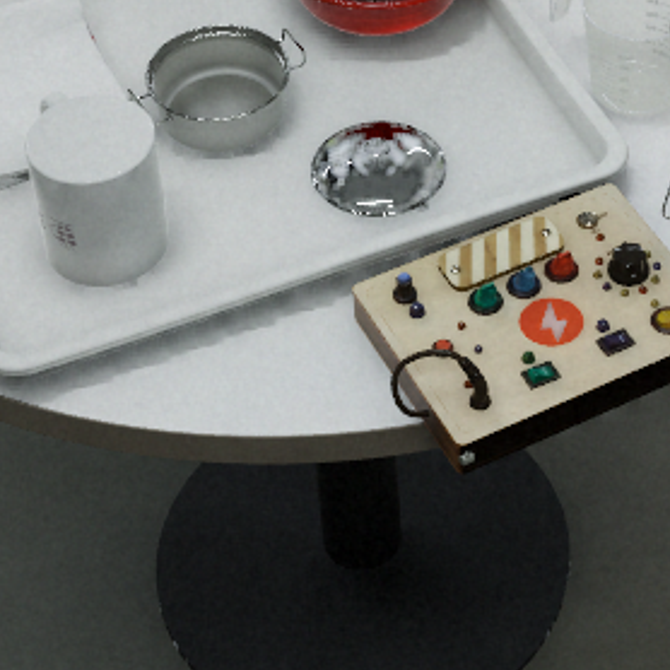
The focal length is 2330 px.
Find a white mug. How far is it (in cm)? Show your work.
Pixel: (121, 218)
Opposite edges: (83, 96), (110, 286)
Size in the image = √((110 − 83)² + (286 − 96)²) = 192 px
Real size ≈ 12.4 cm
Distance = focal length × real size / size in the image = 2330 × 12.4 / 192 = 150.5 cm
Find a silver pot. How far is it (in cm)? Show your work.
Pixel: (237, 109)
Opposite edges: (168, 41), (279, 120)
Size in the image = √((279 − 168)² + (120 − 41)²) = 136 px
Real size ≈ 10.1 cm
Distance = focal length × real size / size in the image = 2330 × 10.1 / 136 = 173.0 cm
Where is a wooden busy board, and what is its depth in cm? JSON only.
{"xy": [543, 341], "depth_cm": 144.5}
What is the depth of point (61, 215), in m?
1.476
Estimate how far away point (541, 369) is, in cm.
142.3
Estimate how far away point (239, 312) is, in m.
1.505
